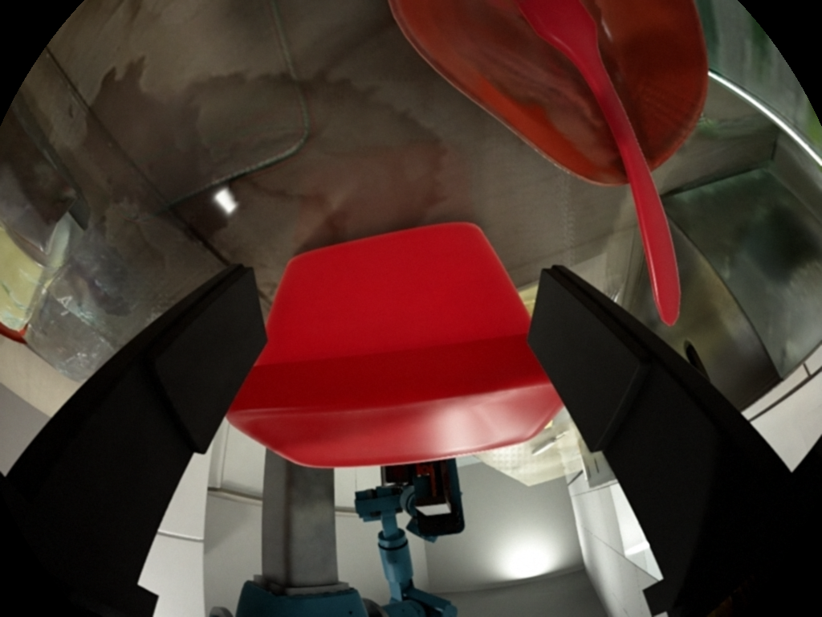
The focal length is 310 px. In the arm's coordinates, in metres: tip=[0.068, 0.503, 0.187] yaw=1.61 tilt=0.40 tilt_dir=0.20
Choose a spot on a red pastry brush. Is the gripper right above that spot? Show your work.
Red pastry brush: pixel (558, 21)
Spot straight below the gripper: (385, 143)
Error right in the image ≈ 0.070 m
Error up in the image ≈ 0.079 m
Image right, in the arm's axes = (cos(yaw), sin(yaw)) = (cos(1.61), sin(1.61)) = (-0.039, 0.999)
Image up, in the arm's axes = (-sin(yaw), cos(yaw)) = (-0.999, -0.039)
Move = error right · image right + error up · image up = 0.070 · (-0.039, 0.999) + 0.079 · (-0.999, -0.039) = (-0.082, 0.067) m
Goal = tip + move = (0.068, 0.503) + (-0.082, 0.067) = (-0.014, 0.570) m
Length of the move = √((-0.082)² + 0.067²) = 0.106 m
Lined up (within 0.02 m)? 0.106 ≥ 0.02, so no
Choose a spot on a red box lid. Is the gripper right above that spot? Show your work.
Red box lid: pixel (344, 426)
Spot straight below the gripper: (385, 143)
Error right in the image ≈ -0.024 m
Error up in the image ≈ -0.077 m
Image right, in the arm's axes = (cos(yaw), sin(yaw)) = (cos(1.61), sin(1.61)) = (-0.039, 0.999)
Image up, in the arm's axes = (-sin(yaw), cos(yaw)) = (-0.999, -0.039)
Move = error right · image right + error up · image up = -0.024 · (-0.039, 0.999) + (-0.077) · (-0.999, -0.039) = (0.078, -0.021) m
Goal = tip + move = (0.068, 0.503) + (0.078, -0.021) = (0.146, 0.482) m
Length of the move = √(0.078² + (-0.021)²) = 0.081 m
Lined up (within 0.02 m)? 0.081 ≥ 0.02, so no
